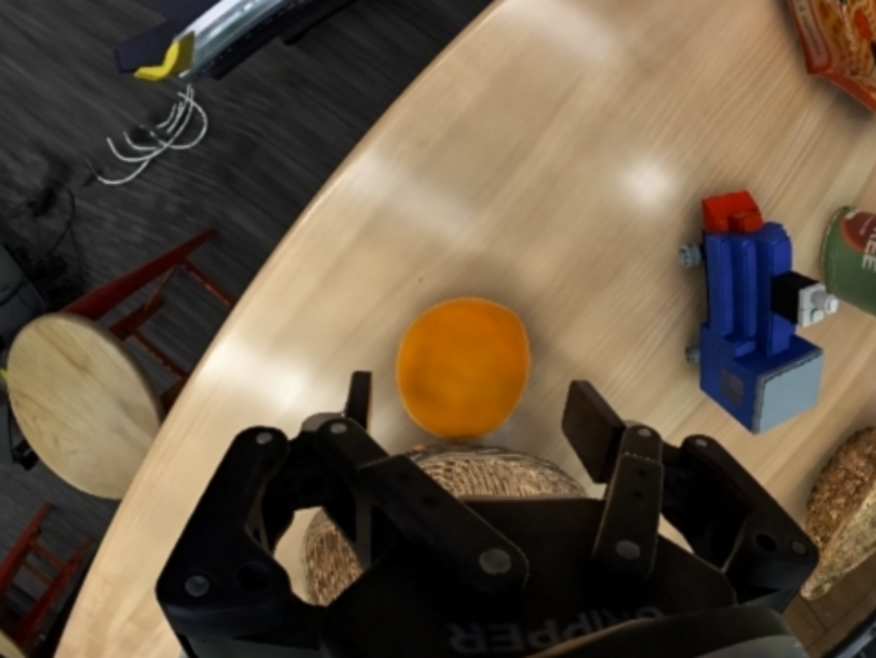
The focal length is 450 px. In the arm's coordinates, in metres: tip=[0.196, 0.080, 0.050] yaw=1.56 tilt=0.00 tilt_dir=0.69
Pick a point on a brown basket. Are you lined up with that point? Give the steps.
Brown basket: at (875, 448)
Spot straight below the gripper: (453, 343)
Error right in the picture ≈ 0.354 m
Error up in the picture ≈ -0.051 m
Picture right, in the arm's axes = (cos(yaw), sin(yaw)) = (cos(1.56), sin(1.56)) = (0.011, 1.000)
Picture up, in the arm's axes = (-sin(yaw), cos(yaw)) = (-1.000, 0.011)
Move = error right × picture right + error up × picture up = 0.354 × (0.011, 1.000) + (-0.051) × (-1.000, 0.011) = (0.055, 0.353) m
New position = tip + move = (0.196, 0.080) + (0.055, 0.353) = (0.251, 0.433) m
Length of the move = √(0.055² + 0.353²) = 0.357 m
Lined up (within 0.02 m)? 0.357 ≥ 0.02, so no
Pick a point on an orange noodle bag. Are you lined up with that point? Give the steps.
Orange noodle bag: at (813, 68)
Spot straight below the gripper: (453, 343)
Error right in the picture ≈ 0.204 m
Error up in the picture ≈ 0.187 m
Picture right, in the arm's axes = (cos(yaw), sin(yaw)) = (cos(1.56), sin(1.56)) = (0.011, 1.000)
Picture up, in the arm's axes = (-sin(yaw), cos(yaw)) = (-1.000, 0.011)
Move = error right × picture right + error up × picture up = 0.204 × (0.011, 1.000) + 0.187 × (-1.000, 0.011) = (-0.185, 0.206) m
New position = tip + move = (0.196, 0.080) + (-0.185, 0.206) = (0.011, 0.286) m
Length of the move = √((-0.185)² + 0.206²) = 0.277 m
Lined up (within 0.02 m)? 0.277 ≥ 0.02, so no
